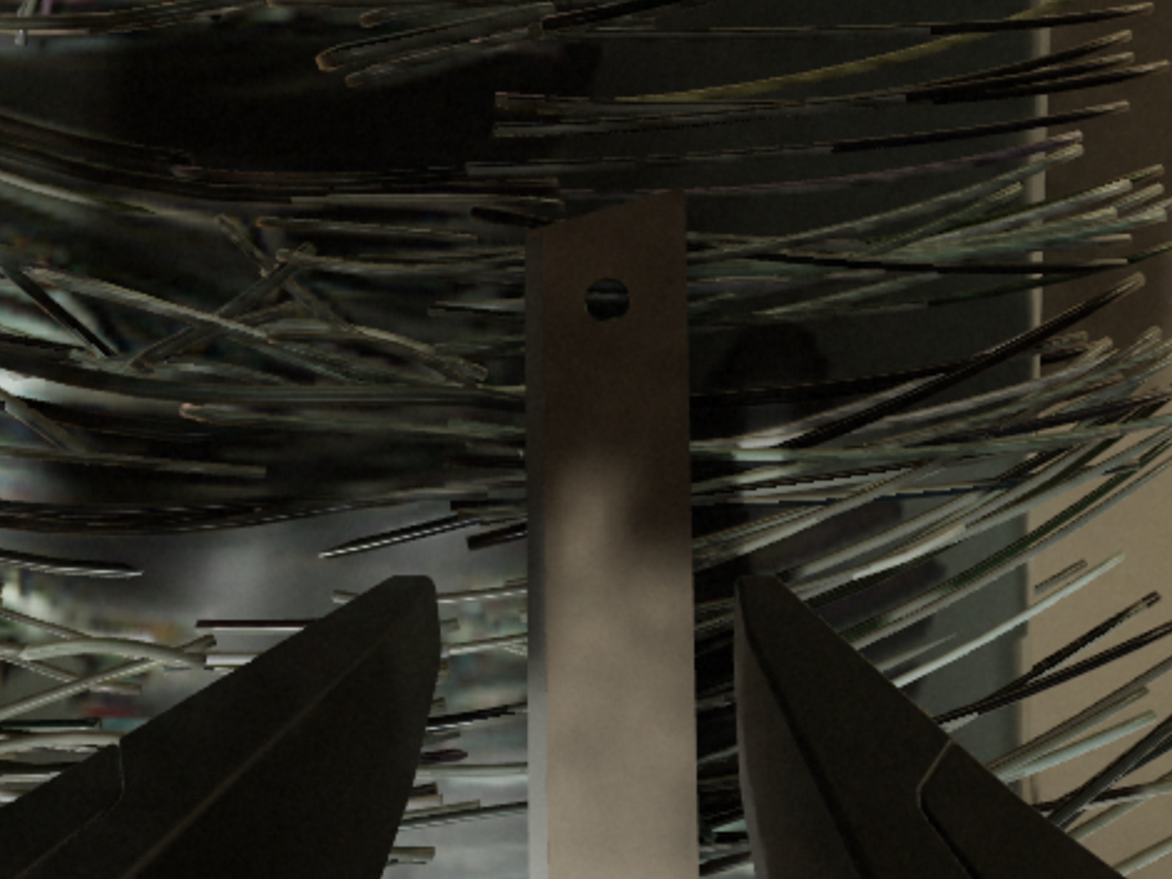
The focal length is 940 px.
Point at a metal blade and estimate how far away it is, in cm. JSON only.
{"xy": [581, 382], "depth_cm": 10.5}
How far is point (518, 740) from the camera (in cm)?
12.4
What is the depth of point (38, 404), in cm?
11.6
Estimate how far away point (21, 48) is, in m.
0.128
